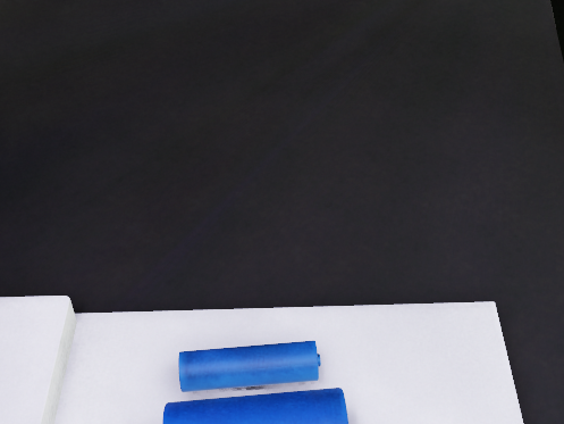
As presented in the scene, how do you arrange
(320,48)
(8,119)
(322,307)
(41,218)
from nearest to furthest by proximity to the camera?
(322,307)
(41,218)
(8,119)
(320,48)

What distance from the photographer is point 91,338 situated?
34.7cm

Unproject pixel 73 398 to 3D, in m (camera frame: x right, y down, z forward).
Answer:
(-0.076, 0.068, 0.327)

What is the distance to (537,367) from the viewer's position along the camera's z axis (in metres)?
0.336

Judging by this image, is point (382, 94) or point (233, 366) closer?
point (233, 366)

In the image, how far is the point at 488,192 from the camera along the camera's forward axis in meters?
0.411

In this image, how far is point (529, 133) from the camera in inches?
17.41

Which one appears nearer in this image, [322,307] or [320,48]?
[322,307]

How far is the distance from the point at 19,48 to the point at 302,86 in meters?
0.168

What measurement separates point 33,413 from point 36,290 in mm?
80

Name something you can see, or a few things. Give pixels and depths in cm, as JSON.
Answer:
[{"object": "thin blue cylinder", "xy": [226, 360], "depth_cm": 31.9}]

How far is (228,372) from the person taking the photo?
0.318 meters

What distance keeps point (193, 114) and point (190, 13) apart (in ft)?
0.340

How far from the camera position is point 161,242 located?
0.394 m

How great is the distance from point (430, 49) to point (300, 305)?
20.5 cm

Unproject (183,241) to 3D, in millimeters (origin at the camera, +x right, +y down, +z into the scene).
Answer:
(-44, 13, 394)

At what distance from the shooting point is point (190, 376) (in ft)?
1.041

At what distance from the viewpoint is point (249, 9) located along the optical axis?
1.774ft
